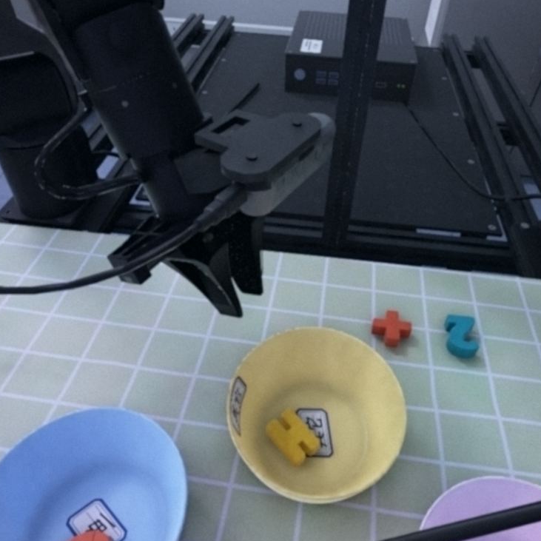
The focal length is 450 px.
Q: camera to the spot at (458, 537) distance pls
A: 9 cm, roughly.
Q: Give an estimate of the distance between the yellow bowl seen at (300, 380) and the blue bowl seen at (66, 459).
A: They're about 17 cm apart.
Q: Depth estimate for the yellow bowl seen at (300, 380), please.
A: Roughly 35 cm.
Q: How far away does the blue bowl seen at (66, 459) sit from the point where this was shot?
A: Depth: 30 cm.
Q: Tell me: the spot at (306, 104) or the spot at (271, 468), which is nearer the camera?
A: I'd say the spot at (271, 468).
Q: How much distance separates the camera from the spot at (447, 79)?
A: It's roughly 91 cm from the lens.
